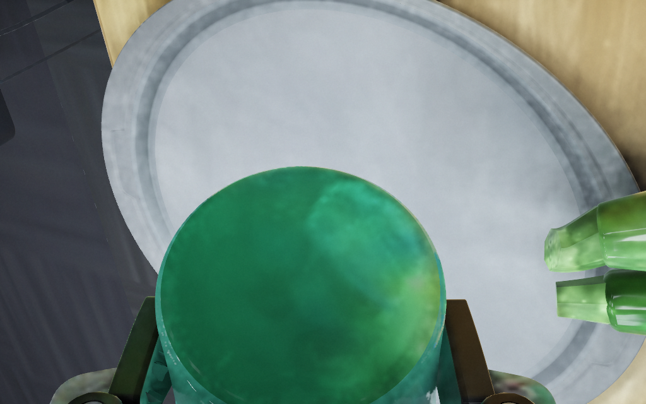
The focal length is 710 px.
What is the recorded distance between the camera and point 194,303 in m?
0.139

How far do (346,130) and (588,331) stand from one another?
0.581 ft

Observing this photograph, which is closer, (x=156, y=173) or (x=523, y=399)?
(x=523, y=399)

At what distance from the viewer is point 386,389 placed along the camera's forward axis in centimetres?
13.0

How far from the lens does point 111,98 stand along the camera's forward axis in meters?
0.457

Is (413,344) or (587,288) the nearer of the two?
(413,344)

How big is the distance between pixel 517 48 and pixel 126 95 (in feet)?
0.816

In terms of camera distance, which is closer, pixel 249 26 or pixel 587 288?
pixel 587 288

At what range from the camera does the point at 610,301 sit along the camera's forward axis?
32.5cm

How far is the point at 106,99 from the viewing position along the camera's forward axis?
1.508 feet

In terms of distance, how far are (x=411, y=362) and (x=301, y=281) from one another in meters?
0.027

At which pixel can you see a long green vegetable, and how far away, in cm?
(624, 224), 29.8 cm

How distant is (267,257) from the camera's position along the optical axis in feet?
0.475

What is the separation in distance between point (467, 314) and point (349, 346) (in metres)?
0.043

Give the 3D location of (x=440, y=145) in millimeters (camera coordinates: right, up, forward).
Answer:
(62, 30, 380)

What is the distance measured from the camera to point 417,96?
0.369 m

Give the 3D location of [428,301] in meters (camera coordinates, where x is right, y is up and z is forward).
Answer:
(0.020, -0.019, 0.139)

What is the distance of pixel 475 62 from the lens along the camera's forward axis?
34.5cm
